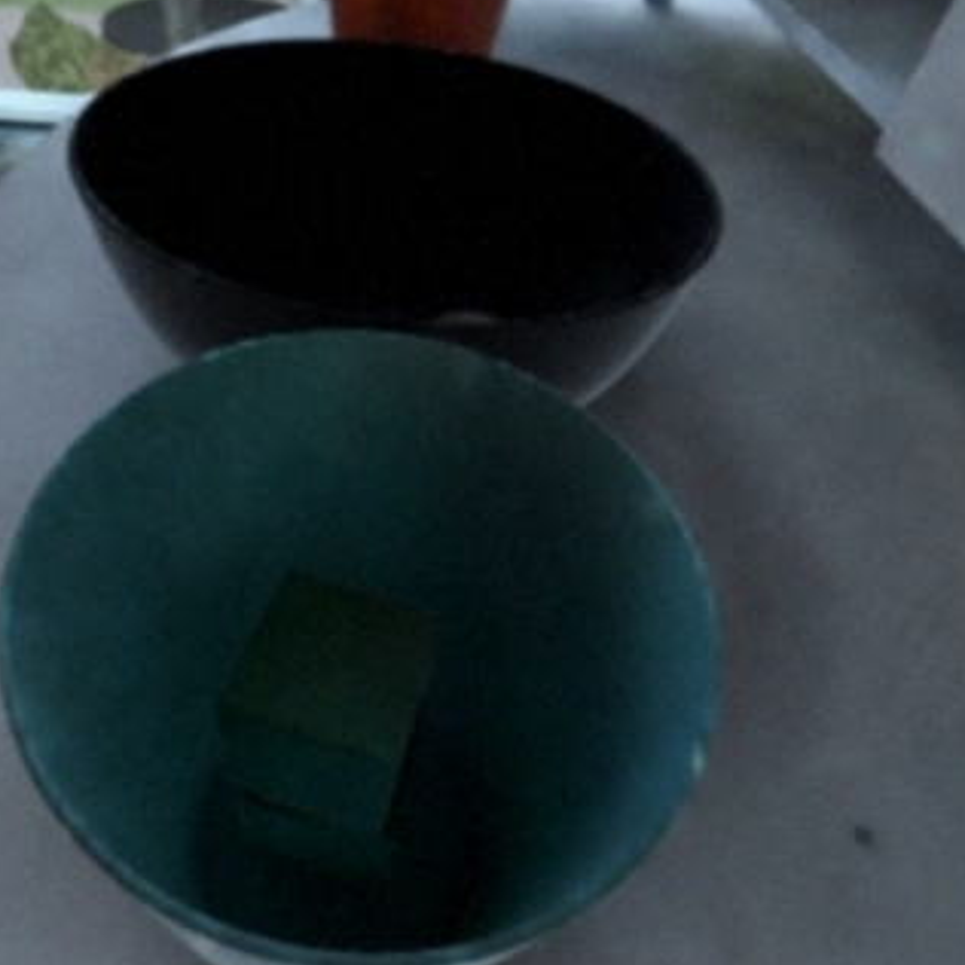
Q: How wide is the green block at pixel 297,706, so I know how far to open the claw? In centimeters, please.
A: 2.6
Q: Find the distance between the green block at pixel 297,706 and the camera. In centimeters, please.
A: 10.3
